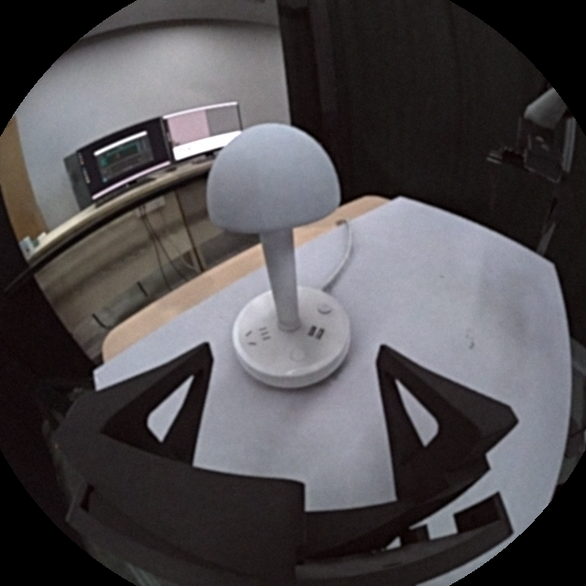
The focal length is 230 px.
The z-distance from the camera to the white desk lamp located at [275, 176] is 4.0 inches.
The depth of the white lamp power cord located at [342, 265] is 13.1 inches.
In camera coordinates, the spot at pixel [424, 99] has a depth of 32.0 inches.
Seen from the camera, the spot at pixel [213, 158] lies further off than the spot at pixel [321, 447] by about 42.4 inches.
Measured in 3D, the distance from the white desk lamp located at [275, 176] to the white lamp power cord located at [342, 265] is 9.8 inches.
